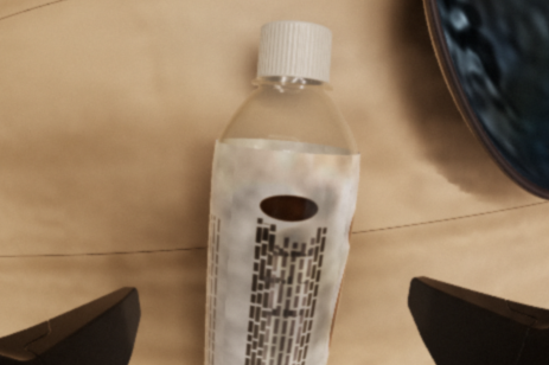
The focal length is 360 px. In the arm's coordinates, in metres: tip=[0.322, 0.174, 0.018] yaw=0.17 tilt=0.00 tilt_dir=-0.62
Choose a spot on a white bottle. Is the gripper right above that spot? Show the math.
White bottle: at (262, 300)
Spot straight below the gripper: (271, 267)
Error right in the image ≈ -0.004 m
Error up in the image ≈ -0.015 m
Image right, in the arm's axes = (cos(yaw), sin(yaw)) = (cos(0.17), sin(0.17)) = (0.986, 0.169)
Image up, in the arm's axes = (-sin(yaw), cos(yaw)) = (-0.169, 0.986)
Move = error right * image right + error up * image up = -0.004 * (0.986, 0.169) + (-0.015) * (-0.169, 0.986) = (-0.001, -0.015) m
Goal = tip + move = (0.322, 0.174) + (-0.001, -0.015) = (0.321, 0.159) m
Distance to move = sqrt((-0.001)^2 + (-0.015)^2) = 0.015 m
Lined up (within 0.02 m)? 0.015 < 0.02, so yes
